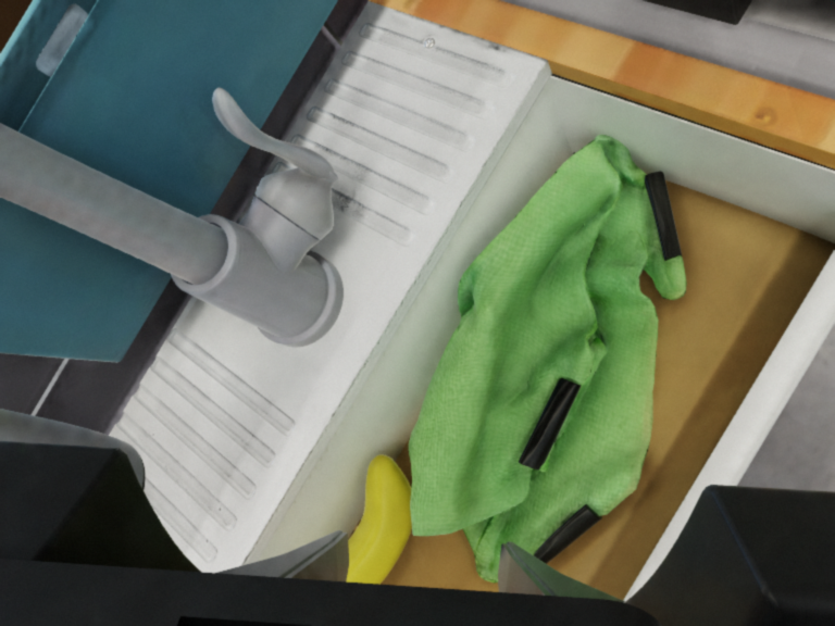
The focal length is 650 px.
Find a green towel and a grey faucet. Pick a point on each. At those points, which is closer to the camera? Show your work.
Green towel: pixel (538, 454), depth ≈ 33.0 cm
Grey faucet: pixel (83, 199), depth ≈ 20.3 cm
Depths: 20.3 < 33.0
Closer to the camera: grey faucet
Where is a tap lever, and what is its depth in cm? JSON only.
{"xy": [294, 186], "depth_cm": 27.7}
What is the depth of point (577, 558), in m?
0.33
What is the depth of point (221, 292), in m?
0.27
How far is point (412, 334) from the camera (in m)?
0.34
